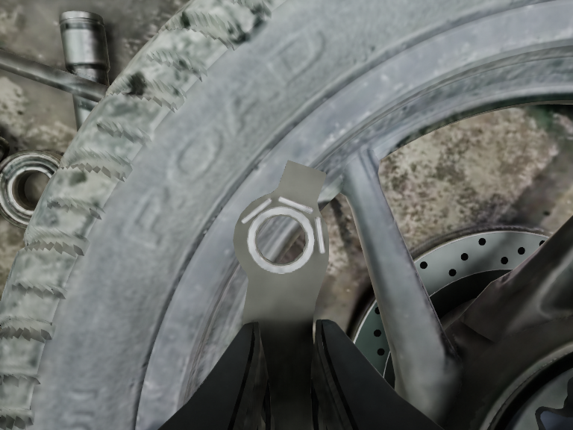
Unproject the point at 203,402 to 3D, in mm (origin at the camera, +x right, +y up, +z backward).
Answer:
(-12, -26, -61)

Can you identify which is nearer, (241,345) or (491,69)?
(241,345)

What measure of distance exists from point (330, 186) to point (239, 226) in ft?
0.465

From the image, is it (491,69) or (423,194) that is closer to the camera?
(491,69)

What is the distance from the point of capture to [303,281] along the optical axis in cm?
9.5

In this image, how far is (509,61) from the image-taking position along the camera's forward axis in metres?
0.212

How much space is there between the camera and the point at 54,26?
28.3cm

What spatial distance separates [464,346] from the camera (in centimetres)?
24.7

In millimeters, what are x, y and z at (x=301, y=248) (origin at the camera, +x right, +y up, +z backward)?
(11, -24, -307)

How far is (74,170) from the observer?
178 mm

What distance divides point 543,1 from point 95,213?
0.721 feet

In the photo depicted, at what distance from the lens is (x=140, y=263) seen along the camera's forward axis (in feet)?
0.593

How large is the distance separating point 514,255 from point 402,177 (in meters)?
0.097

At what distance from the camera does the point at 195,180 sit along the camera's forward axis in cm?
18.0

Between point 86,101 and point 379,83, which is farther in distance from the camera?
point 86,101

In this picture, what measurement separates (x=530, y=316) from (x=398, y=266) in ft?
0.244

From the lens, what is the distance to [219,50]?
0.170 metres
